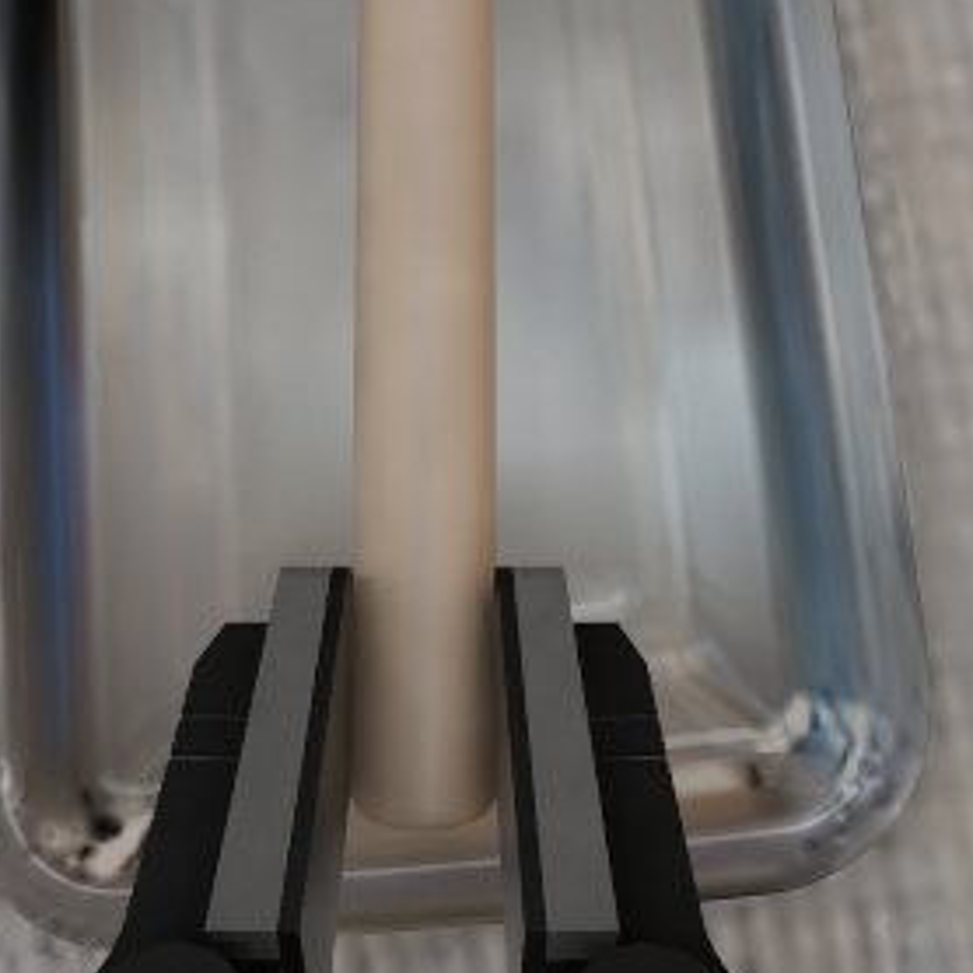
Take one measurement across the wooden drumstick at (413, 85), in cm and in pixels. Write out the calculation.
True size ≈ 1.5 cm
Endpoints: (357, 85), (493, 85)
Apparent size = 493 - 357 = 136 px
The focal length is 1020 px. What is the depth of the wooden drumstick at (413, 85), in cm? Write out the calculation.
Depth = focal length * true size / apparent size = 1020 * 1.5 / 136 = 11.2 cm
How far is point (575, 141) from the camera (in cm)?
23.1
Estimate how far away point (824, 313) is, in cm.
20.7
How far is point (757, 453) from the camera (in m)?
0.221
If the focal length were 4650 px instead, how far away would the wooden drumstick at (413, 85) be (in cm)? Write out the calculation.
Depth = focal length * true size / apparent size = 4650 * 1.5 / 136 = 51.3 cm
